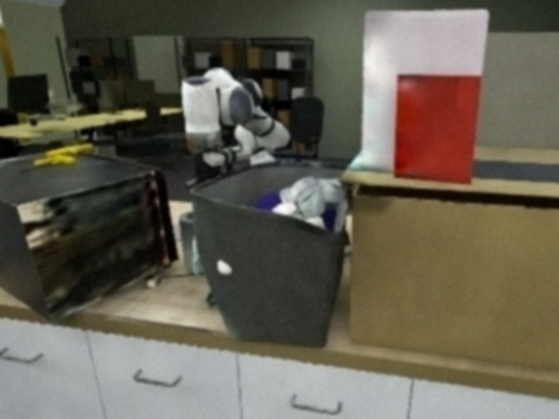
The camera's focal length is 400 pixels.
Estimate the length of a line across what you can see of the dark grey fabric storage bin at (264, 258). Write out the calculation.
Actual size ≈ 42.7 cm
Edge pixels: (255, 341), (273, 162)
Size in the image = √((273 - 255)² + (341 - 162)²) = 180 px
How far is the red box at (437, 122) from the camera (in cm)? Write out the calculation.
Actual size ≈ 16.7 cm
Edge pixels: (435, 180), (439, 76)
Size in the image = √((439 - 435)² + (180 - 76)²) = 104 px
Distance from the camera = focal length · actual size / size in the image = 400 · 16.7 / 104 = 64.2 cm
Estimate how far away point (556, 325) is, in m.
0.72
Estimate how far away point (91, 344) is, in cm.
94.3
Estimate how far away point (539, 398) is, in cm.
76.0
